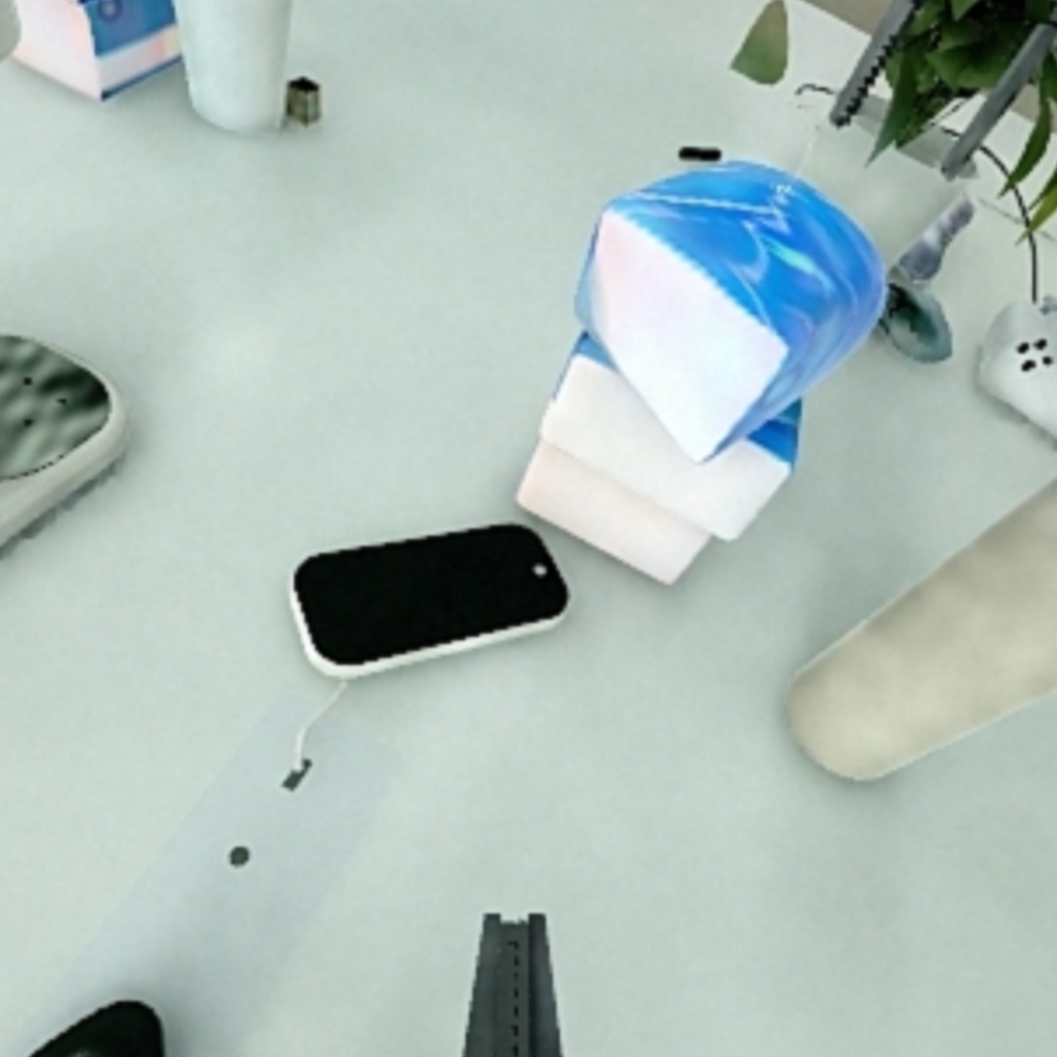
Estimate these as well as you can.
> In this picture, how far from the camera is the teal oval shell at pixel x=904, y=320? No need to be exact. Don't use digits.
sixty centimetres
> To pick up the tissue pack at pixel x=726, y=288, how wide is it across? No need to be exact. Don't use digits.
ten centimetres
> Work out how long the black rounded slab at pixel x=474, y=593 is. No need to be exact. Don't use digits.
thirteen centimetres
> How far away from the viewer does the black rounded slab at pixel x=474, y=593 sit? No need to be exact. Don't use digits.
thirty-two centimetres
> Is it the white game controller at pixel x=1023, y=337 or the tissue pack at pixel x=726, y=288 that's closer to the camera?
the tissue pack
